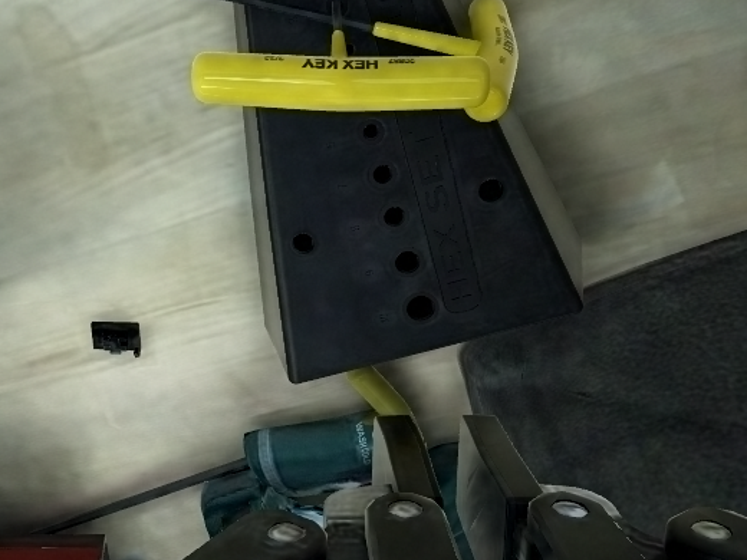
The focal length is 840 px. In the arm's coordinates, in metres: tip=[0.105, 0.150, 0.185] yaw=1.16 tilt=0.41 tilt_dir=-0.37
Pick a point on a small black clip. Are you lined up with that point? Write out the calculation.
Small black clip: at (130, 336)
Where the gripper would land: (354, 89)
Offset right in the image ≈ -0.102 m
Offset up in the image ≈ -0.141 m
Image right, in the arm's axes = (cos(yaw), sin(yaw)) = (cos(1.16), sin(1.16)) = (0.399, 0.917)
Image up, in the arm's axes = (-sin(yaw), cos(yaw)) = (-0.917, 0.399)
Move = offset right × image right + offset up × image up = -0.102 × (0.399, 0.917) + (-0.141) × (-0.917, 0.399) = (0.089, -0.150) m
New position = tip + move = (0.105, 0.150) + (0.089, -0.150) = (0.194, 0.000) m
Length of the move = √(0.089² + (-0.150)²) = 0.174 m
Lined up (within 0.02 m)? 0.174 ≥ 0.02, so no
